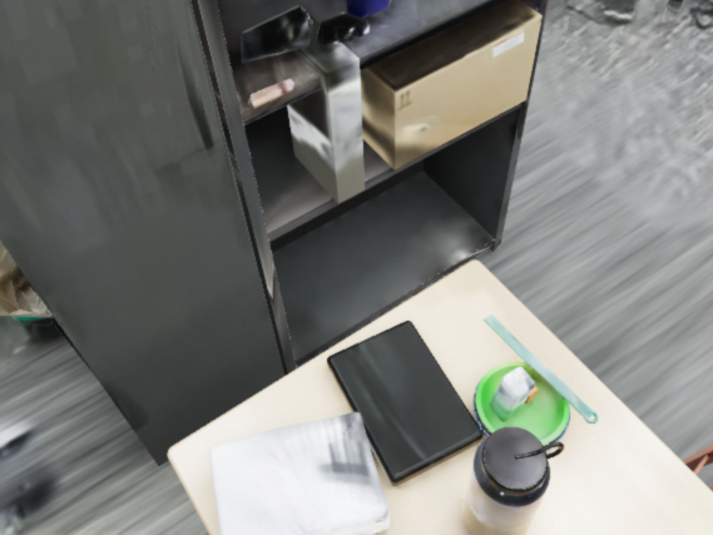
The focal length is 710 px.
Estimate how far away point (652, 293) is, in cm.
227.6
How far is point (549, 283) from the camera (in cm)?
231.5
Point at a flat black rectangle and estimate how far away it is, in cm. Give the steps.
Location: (399, 399)
Edges: (371, 337), (439, 464)
Span in pixels = √((439 − 371)² + (464 − 337)²) = 144 px
True span ≈ 21.9 cm
Distance = focal length × true span / span in pixels = 710 × 21.9 / 144 = 108.0 cm
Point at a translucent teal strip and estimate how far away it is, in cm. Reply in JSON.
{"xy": [508, 336], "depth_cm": 108.1}
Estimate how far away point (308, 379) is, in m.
1.10
